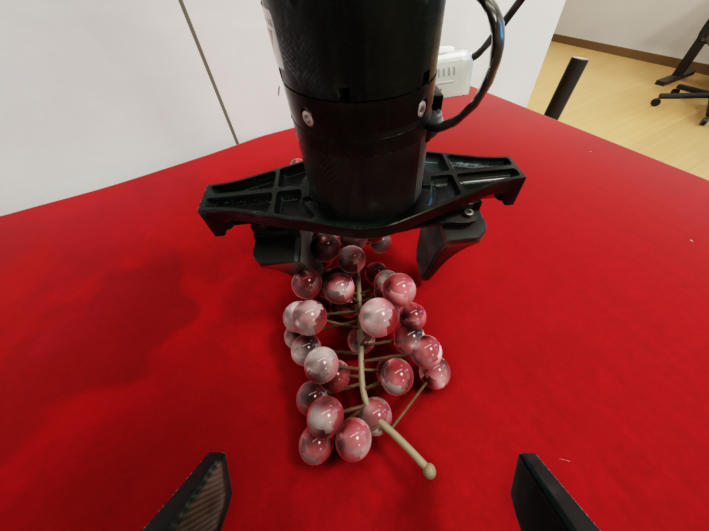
Q: lateral/vertical alignment correction for the spot at (90, 284)
A: left by 226 mm; up by 7 mm
Q: What about the spot at (322, 434), within 50 mm of the jaw tips? Answer yes or no.
A: yes
Q: Given the gripper's current pointing direction, how far ahead of the fingertips is the spot at (90, 284)?
A: 132 mm
